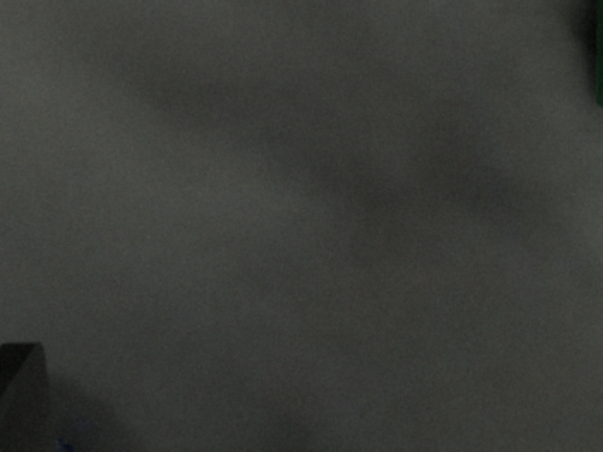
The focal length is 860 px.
Operator: What's the distance to the spot at pixel [568, 167] from the camera position? [cm] Answer in JSON.
Robot: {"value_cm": 27.9}
Operator: From the camera, how far is the spot at pixel [449, 40]? [cm] Answer in JSON.
Robot: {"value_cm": 26.5}
Operator: What's the z-distance of the spot at pixel [105, 132] from the camera? [cm] Answer in JSON.
Robot: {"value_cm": 27.2}
